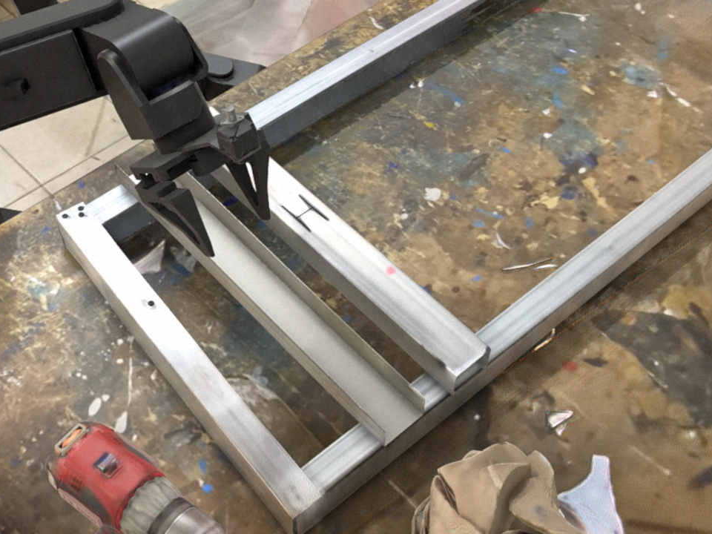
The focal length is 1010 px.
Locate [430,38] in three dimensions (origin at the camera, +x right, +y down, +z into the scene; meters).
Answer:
(0.105, -0.322, 1.418)

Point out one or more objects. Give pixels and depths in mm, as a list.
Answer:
- metal stud [420, 318]: 1024 mm
- metal track [321, 345]: 1042 mm
- silver metal bar [279, 475]: 954 mm
- red cordless drill [133, 496]: 747 mm

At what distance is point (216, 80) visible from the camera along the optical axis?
5.519 ft

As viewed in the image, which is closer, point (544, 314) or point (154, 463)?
point (154, 463)

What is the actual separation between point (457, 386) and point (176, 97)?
0.404 metres

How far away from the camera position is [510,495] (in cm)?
91.2

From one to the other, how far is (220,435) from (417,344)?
0.704 ft

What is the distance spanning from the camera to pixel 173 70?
0.859m

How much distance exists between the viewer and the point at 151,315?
1.059 m

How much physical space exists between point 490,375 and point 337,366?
168mm

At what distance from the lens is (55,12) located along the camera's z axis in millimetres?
874

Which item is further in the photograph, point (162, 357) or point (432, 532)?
point (162, 357)

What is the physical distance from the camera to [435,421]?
1.039 metres

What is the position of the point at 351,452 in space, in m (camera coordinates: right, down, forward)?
(-0.004, 0.178, 0.973)

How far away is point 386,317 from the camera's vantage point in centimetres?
103.0

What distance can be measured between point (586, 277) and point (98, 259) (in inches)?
21.01

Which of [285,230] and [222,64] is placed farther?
[222,64]

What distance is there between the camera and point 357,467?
0.964 m
